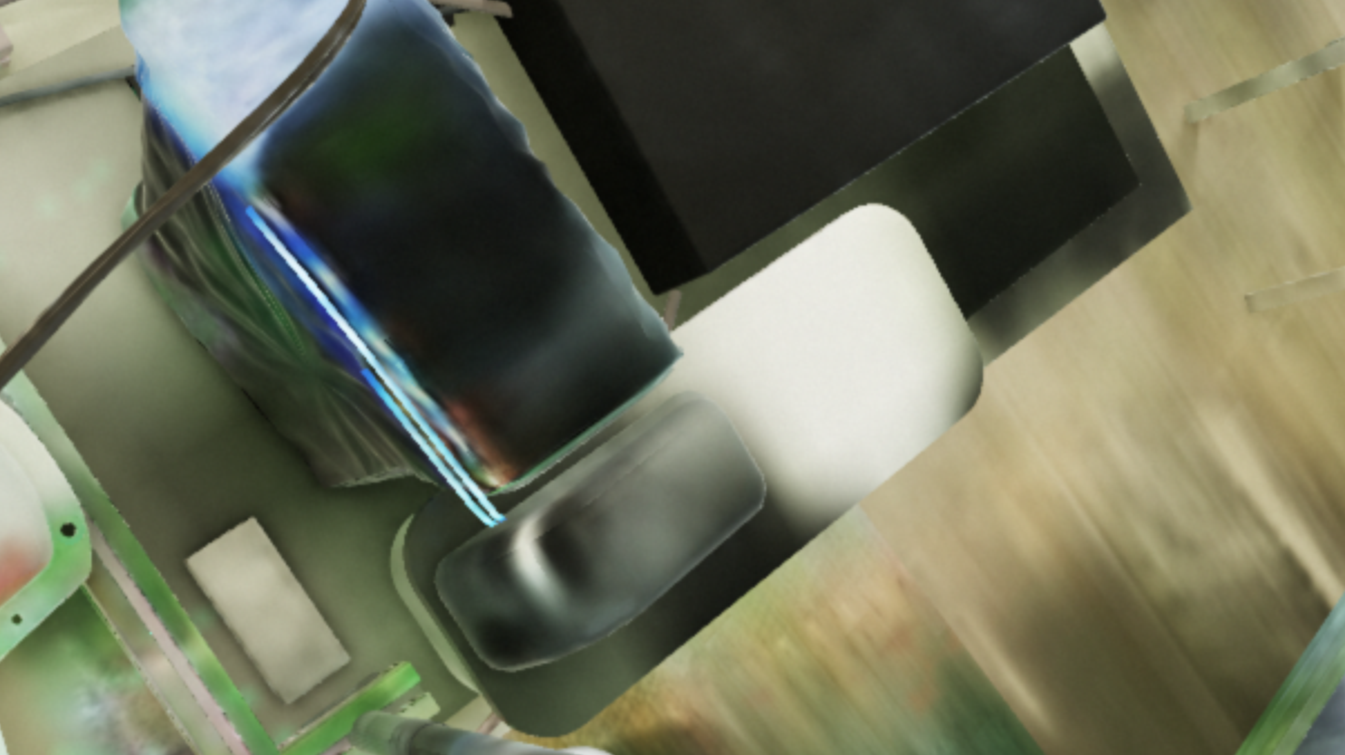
What is the distance between the camera and the off-white rectangular block located at [296, 642]?
(A) 0.473 m (B) 0.242 m (C) 0.925 m
Answer:
(C) 0.925 m
The dark grey rounded container located at [535, 579]: how long?
(A) 0.108 m (B) 0.194 m
Answer:
(B) 0.194 m
